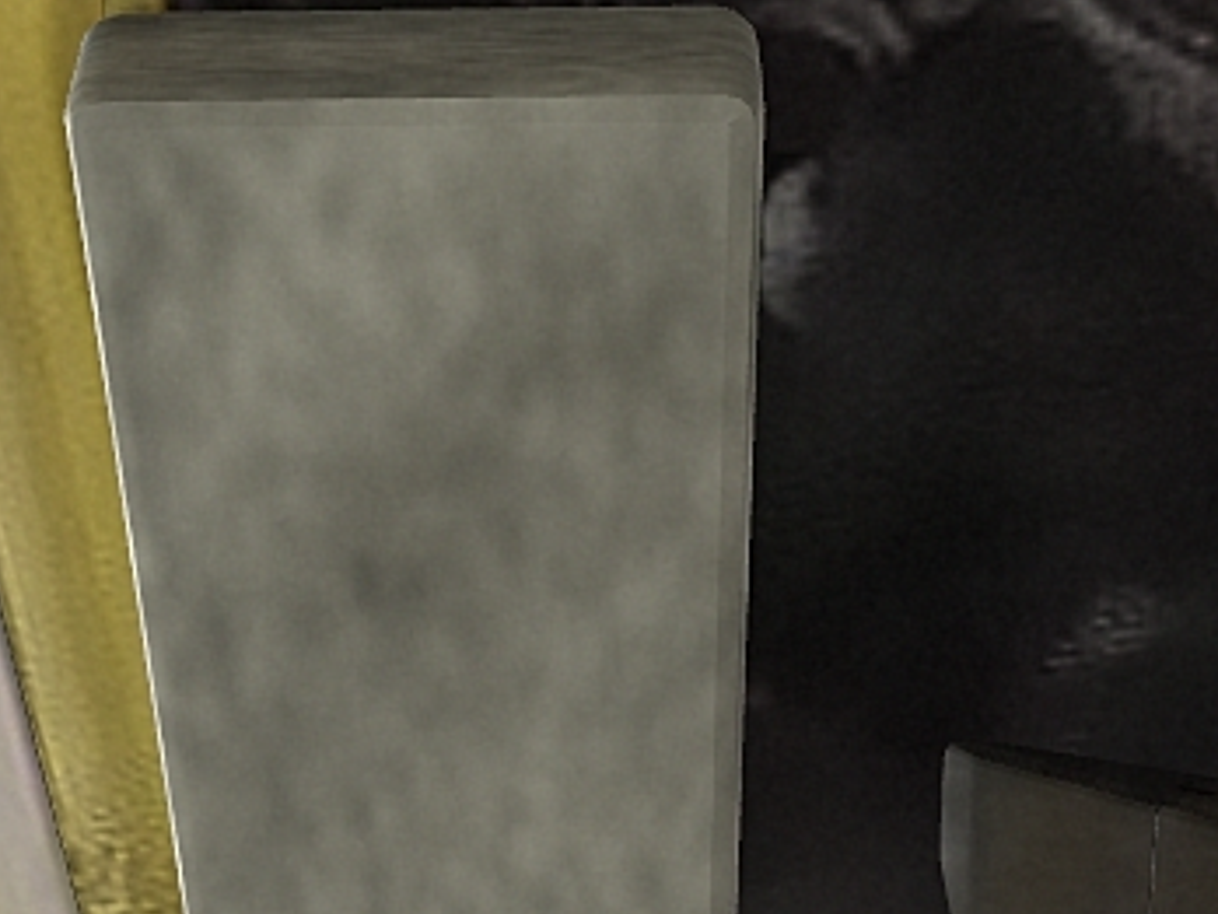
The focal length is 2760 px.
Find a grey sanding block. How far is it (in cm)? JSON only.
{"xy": [390, 253], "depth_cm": 21.0}
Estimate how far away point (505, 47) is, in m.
0.206
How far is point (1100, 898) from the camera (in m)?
0.174
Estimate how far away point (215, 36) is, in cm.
20.8
